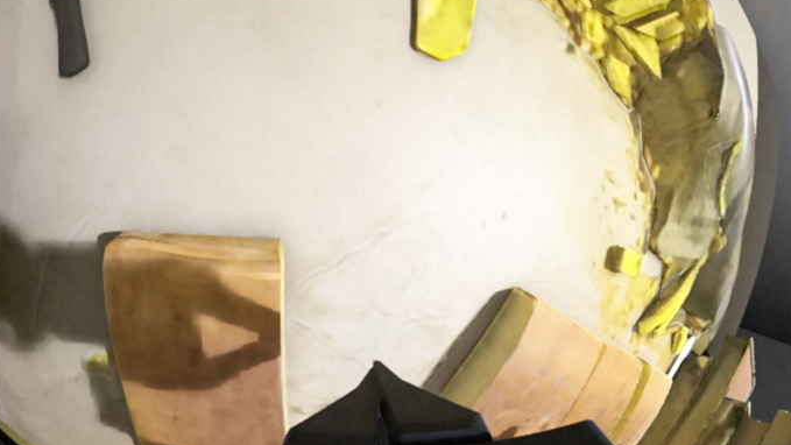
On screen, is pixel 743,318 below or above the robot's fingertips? above
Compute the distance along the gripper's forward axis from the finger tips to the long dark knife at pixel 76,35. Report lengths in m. ~0.040 metres
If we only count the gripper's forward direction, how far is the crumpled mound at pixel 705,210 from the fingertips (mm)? ~111 millimetres
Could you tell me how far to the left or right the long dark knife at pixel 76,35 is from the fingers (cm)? 19.4 centimetres to the left
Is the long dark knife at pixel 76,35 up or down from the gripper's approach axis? up
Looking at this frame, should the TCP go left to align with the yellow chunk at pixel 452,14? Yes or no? no
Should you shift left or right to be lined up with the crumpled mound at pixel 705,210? right
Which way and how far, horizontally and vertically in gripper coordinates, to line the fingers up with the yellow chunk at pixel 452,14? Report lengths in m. 0.055 metres to the right / 0.190 metres up
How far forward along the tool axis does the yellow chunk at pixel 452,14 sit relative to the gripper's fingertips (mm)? ~93 millimetres
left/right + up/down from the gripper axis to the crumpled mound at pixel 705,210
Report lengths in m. 0.349 metres to the right / 0.051 metres up
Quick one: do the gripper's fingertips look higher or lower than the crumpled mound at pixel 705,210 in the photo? lower
